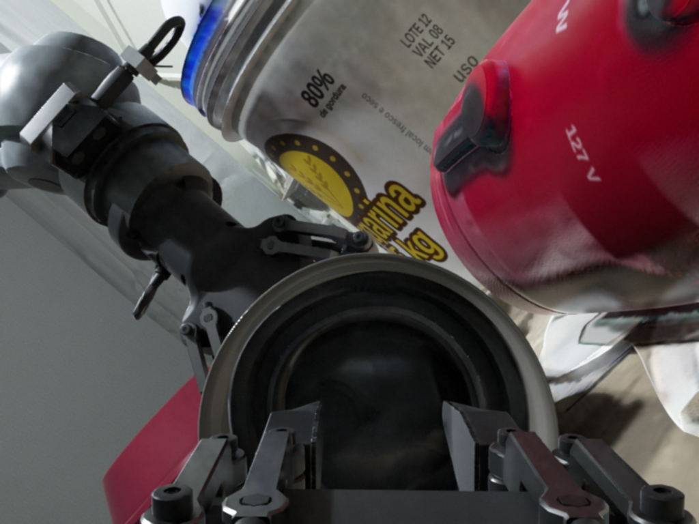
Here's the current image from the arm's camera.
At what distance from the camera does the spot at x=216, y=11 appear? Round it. 50 cm
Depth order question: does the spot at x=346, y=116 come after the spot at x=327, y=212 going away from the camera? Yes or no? no
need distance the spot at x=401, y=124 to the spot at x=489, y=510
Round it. 40 cm
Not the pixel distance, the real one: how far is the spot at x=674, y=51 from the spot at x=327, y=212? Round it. 148 cm
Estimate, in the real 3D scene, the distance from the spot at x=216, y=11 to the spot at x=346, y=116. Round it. 11 cm
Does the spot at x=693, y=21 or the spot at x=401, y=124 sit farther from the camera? the spot at x=401, y=124
